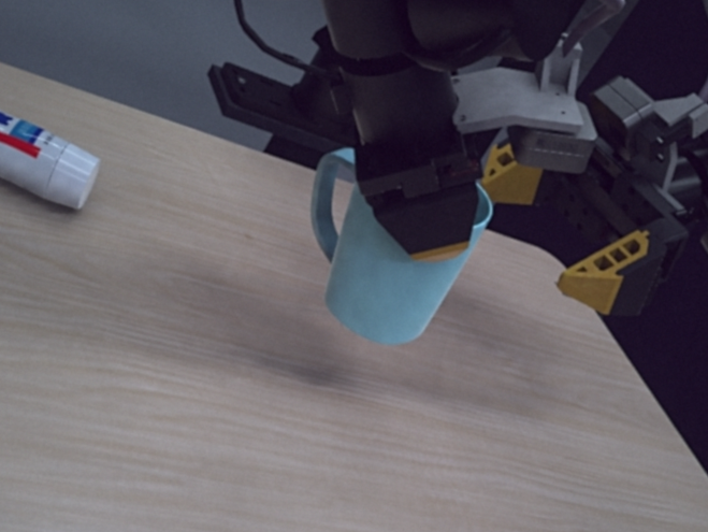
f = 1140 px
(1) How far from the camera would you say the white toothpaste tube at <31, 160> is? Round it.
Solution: 29 inches
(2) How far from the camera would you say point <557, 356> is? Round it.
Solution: 39 inches
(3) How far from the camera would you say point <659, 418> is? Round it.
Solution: 39 inches
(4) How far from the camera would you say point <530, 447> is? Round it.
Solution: 33 inches
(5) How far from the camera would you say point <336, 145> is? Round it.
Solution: 43 inches
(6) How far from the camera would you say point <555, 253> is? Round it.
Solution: 102 inches
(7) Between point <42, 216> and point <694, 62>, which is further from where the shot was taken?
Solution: point <694, 62>
